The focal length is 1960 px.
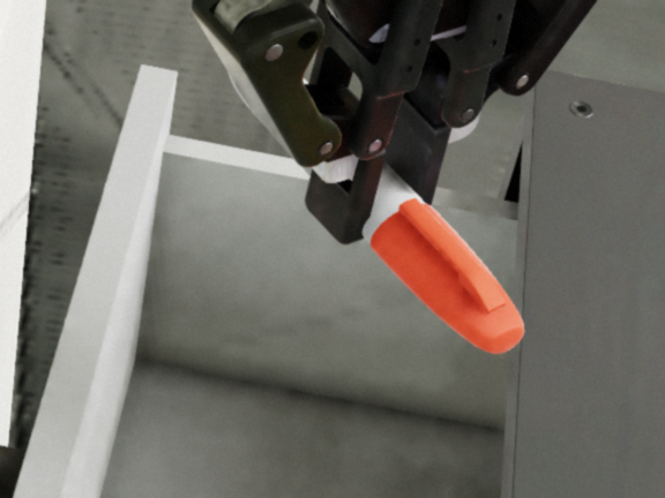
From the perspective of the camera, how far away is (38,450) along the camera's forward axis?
59.5cm

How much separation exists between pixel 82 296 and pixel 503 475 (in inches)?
5.90

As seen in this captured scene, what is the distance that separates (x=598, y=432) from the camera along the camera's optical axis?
605 mm

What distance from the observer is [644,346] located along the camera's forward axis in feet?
2.083

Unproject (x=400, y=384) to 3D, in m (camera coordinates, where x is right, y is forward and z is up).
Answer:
(0.028, 0.811, -0.056)

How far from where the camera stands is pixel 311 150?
52.4 centimetres

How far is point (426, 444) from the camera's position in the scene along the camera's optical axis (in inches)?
31.92

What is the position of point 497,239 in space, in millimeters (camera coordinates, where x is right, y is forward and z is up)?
(63, 747, 4)

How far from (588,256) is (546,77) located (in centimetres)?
9.2

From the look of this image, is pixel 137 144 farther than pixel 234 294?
No

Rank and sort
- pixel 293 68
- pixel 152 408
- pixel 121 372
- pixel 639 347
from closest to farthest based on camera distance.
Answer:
pixel 293 68, pixel 639 347, pixel 121 372, pixel 152 408

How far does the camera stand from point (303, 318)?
2.591 ft

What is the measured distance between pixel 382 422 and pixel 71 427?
236 millimetres

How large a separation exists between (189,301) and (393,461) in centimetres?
10.6

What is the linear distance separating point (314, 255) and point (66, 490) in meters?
0.196

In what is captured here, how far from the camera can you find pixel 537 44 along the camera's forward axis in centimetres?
55.5

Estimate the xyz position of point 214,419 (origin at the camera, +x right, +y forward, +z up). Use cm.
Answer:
(-4.8, 80.2, -7.0)

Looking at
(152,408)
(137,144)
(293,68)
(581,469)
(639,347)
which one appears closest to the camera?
(293,68)

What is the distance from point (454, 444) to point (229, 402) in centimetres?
9.5

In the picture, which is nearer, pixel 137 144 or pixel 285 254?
pixel 137 144

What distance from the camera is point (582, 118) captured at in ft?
2.335

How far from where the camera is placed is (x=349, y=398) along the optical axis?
32.30 inches

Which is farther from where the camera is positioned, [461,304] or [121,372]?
[121,372]
